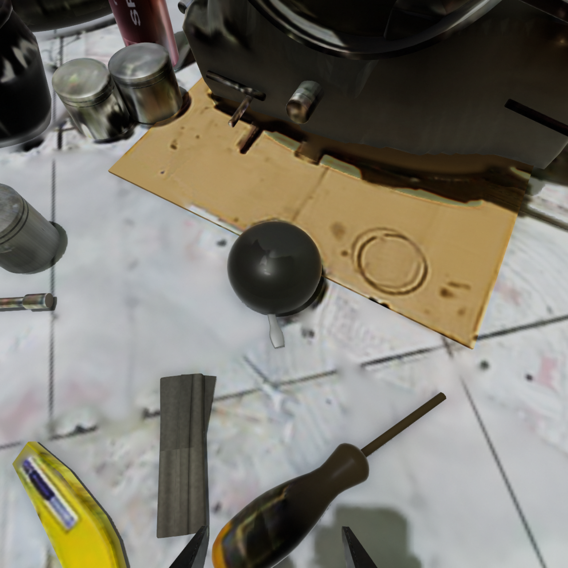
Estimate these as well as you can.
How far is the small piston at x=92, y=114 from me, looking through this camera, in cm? around 34.3 cm
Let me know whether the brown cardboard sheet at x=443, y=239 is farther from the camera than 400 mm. no
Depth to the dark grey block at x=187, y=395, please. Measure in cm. around 25.7 cm
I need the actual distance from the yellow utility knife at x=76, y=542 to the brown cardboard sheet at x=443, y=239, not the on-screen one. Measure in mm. around 354 mm
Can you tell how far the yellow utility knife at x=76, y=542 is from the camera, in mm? around 220 mm
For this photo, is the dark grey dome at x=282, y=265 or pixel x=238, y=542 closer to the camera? pixel x=238, y=542
